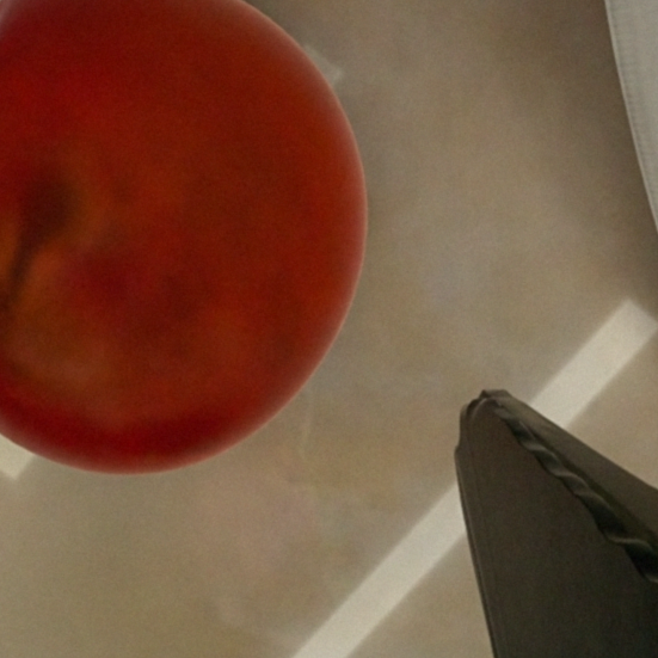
Tell the distance of the fingers tips to the red apple located at (117, 259). Give it in m. Digits only. 0.017
How far in front of the tool tip does point (541, 174) sit along the gripper's axis, ignoring sideways offset, in m? Digits only. 0.068
In gripper-forward terms, how far away is point (228, 576) from the tips, in m? Digits only. 0.018
Point (228, 576), left of the hand or right of it? right
